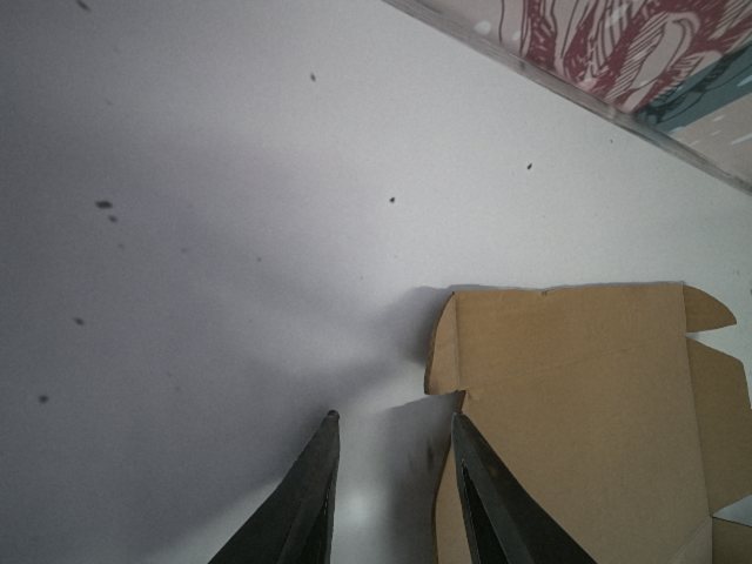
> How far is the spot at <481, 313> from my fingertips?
2.7 in
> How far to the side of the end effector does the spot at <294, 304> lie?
Left 1.5 in
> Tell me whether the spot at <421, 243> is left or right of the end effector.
Right
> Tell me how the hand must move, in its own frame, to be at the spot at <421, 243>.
Right 0.5 in, then up 2.1 in, then forward 2.2 in
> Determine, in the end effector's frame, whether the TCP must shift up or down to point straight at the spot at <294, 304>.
Up
